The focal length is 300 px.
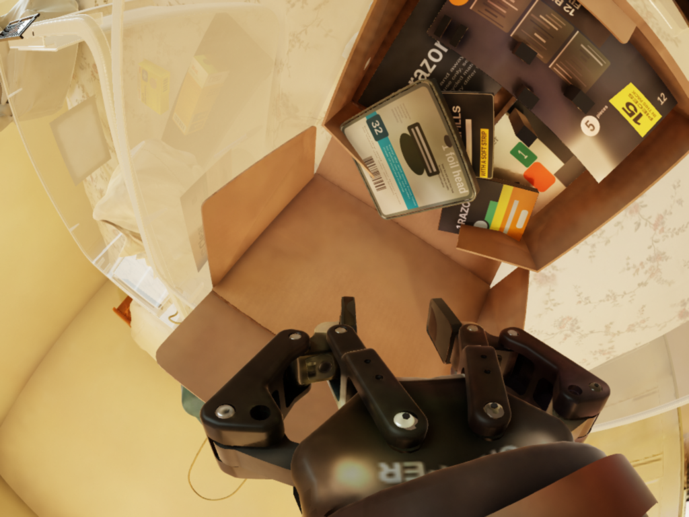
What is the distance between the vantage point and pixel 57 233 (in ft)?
3.041

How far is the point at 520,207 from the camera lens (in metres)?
0.278

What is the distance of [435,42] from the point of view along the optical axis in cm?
21.7

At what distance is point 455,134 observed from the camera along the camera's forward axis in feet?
0.699

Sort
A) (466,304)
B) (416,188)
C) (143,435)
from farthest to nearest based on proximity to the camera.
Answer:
(143,435) > (466,304) > (416,188)

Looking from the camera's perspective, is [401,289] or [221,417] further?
[401,289]

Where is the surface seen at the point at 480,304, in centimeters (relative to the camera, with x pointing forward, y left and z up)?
(36.2, -18.0, -6.1)

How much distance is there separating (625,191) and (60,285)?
80.96 inches

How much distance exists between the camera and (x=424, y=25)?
0.686 feet

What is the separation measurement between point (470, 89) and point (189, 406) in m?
0.469

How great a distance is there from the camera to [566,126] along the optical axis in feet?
0.609

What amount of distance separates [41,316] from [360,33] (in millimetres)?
1949

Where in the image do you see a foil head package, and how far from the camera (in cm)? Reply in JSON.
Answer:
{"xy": [417, 151], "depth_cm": 23.6}

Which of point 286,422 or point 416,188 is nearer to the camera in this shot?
point 286,422

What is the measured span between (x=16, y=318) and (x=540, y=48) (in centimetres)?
194.9

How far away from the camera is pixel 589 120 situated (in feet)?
0.558

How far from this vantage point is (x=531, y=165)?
0.265 metres

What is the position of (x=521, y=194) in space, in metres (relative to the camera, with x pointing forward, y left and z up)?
(0.268, -0.184, 0.067)
